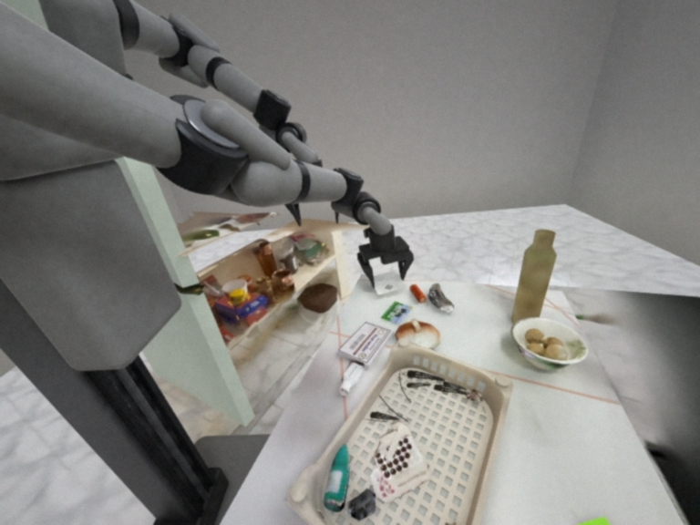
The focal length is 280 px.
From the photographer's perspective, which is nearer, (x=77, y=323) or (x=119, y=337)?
(x=77, y=323)

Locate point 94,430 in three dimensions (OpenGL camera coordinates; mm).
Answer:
(-491, -323, -545)

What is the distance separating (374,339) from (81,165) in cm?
50.5

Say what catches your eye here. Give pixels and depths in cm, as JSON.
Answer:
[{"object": "beige plastic basket", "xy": [399, 358], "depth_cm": 47.6}, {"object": "white card", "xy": [380, 279], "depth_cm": 70.1}, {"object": "tall olive-brown container", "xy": [533, 293], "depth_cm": 49.4}, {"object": "white printed box", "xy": [370, 341], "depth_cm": 53.4}]

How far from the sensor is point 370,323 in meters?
0.580

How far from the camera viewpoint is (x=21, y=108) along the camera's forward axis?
207 millimetres

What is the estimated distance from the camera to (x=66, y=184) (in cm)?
35.0

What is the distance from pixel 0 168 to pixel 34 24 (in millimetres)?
154

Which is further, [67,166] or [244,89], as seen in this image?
[244,89]

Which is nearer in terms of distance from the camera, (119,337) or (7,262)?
(7,262)

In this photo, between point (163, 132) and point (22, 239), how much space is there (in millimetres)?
222

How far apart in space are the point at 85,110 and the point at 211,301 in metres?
0.975

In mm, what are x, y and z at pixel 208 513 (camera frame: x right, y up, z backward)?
(-377, -668, -755)

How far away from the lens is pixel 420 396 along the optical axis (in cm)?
43.4

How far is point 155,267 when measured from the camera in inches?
19.03

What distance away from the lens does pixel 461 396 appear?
42.5 cm

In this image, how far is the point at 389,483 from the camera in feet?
1.097

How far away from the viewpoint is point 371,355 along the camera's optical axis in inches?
19.73
